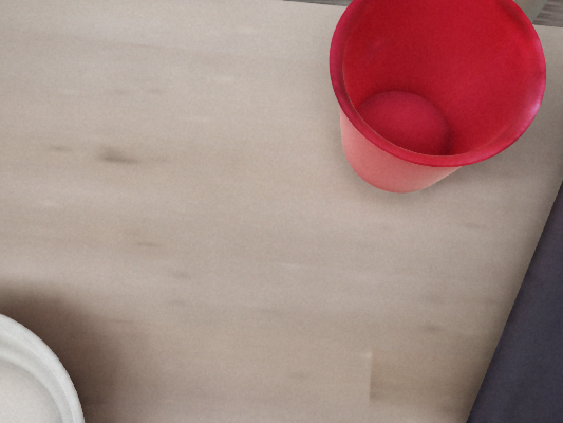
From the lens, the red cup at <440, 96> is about 34.9cm away.
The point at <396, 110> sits 35.6cm from the camera.
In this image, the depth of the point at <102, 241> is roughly 33.7cm.
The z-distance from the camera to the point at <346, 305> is 33.4cm.
